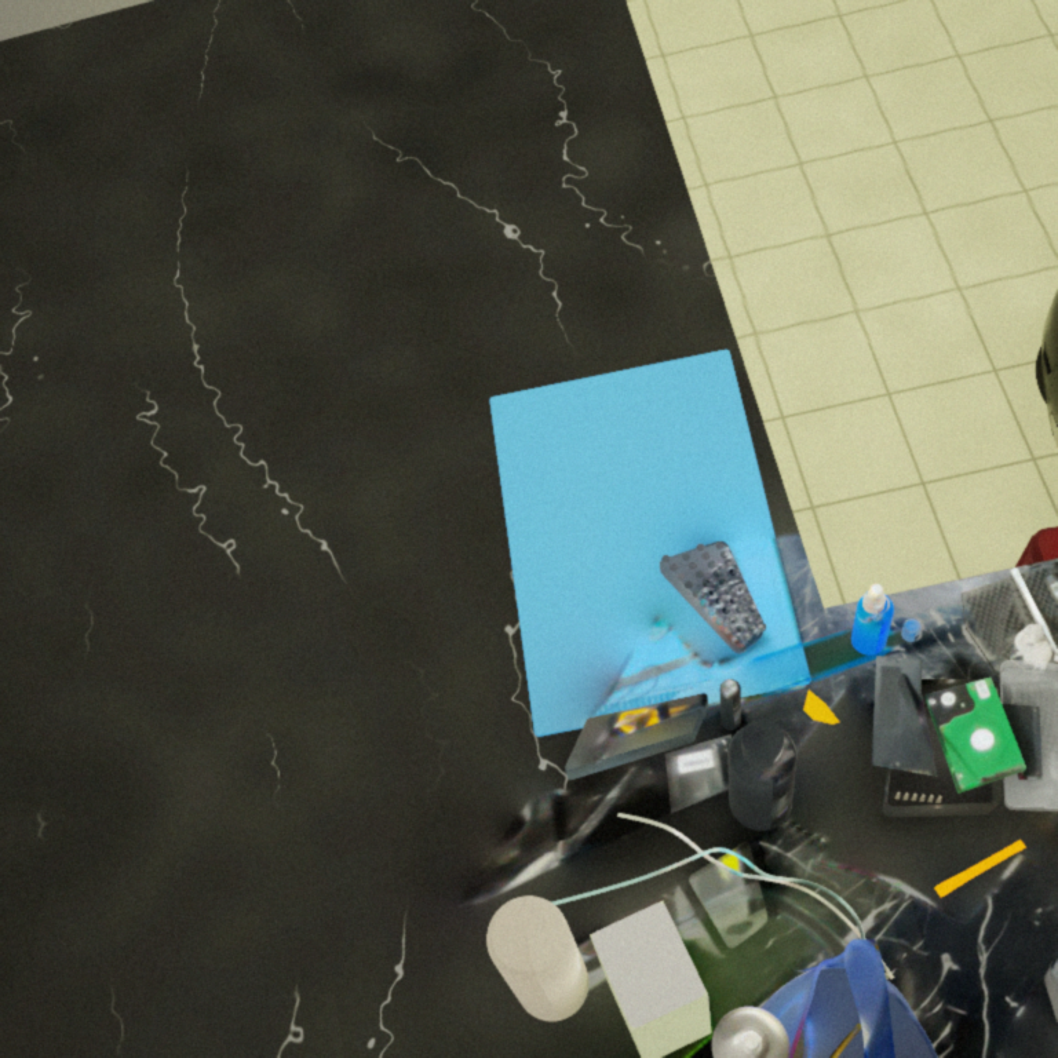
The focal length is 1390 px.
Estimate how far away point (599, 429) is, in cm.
167.2
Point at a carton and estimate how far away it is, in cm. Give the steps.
Position in the image: (657, 963)
Edges: (615, 999), (694, 964)
Apparent size = sqrt((694 - 615)**2 + (999 - 964)**2) = 86 px
Actual size ~ 7.2 cm
Depth = focal length * actual size / apparent size = 1390 * 7.2 / 86 = 116.4 cm
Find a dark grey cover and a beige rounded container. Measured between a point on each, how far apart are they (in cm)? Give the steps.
Dark grey cover: at (896, 723), depth ~ 139.8 cm
Beige rounded container: at (533, 973), depth ~ 117.7 cm
Offset in the image plane ~ 40.6 cm
Depth offset = 139.8 - 117.7 = 22.1 cm
Total distance = sqrt(offset in the image plane**2 + depth offset**2) = sqrt(40.6**2 + 22.1**2) = 46.2 cm
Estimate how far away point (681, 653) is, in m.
1.514
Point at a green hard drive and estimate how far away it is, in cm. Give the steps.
Position in the image: (982, 718)
Edges: (958, 684), (992, 782)
Apparent size = sqrt((992 - 958)**2 + (782 - 684)**2) = 104 px
Actual size ~ 10.3 cm
Depth = focal length * actual size / apparent size = 1390 * 10.3 / 104 = 137.7 cm
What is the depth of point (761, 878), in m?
1.379
